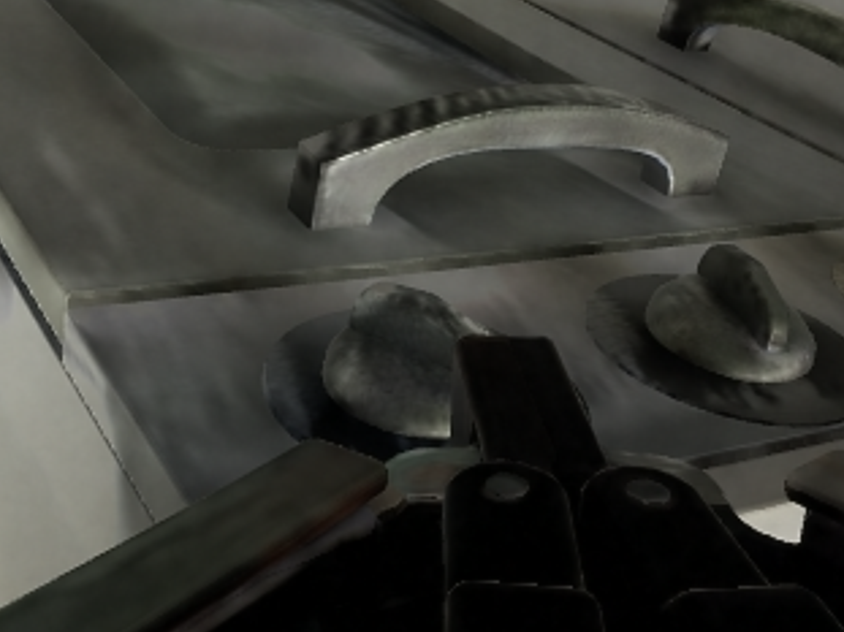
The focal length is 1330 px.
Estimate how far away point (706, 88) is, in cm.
44.6
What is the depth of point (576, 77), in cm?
42.8
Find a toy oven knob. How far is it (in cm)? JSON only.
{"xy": [723, 326], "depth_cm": 26.5}
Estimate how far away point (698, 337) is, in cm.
26.3
